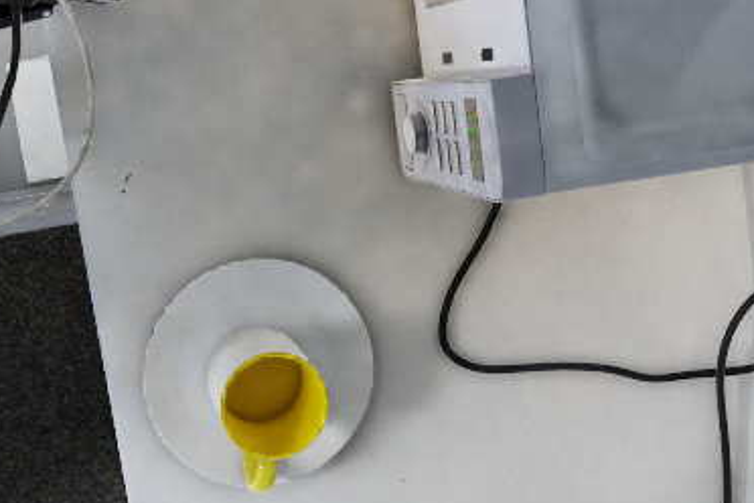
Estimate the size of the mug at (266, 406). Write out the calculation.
Actual size ≈ 8.5 cm
Opposite edges: (223, 424), (324, 382)
Size in pixels = sqrt((324 - 223)^2 + (424 - 382)^2) = 109 px
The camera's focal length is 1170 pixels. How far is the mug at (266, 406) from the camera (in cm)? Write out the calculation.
Depth = focal length * actual size / size in pixels = 1170 * 8.5 / 109 = 91.2 cm
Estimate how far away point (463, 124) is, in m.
0.779
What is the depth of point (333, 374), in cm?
97.0
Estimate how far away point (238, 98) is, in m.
0.942
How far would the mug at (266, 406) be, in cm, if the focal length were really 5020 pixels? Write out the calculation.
Depth = focal length * actual size / size in pixels = 5020 * 8.5 / 109 = 391.5 cm
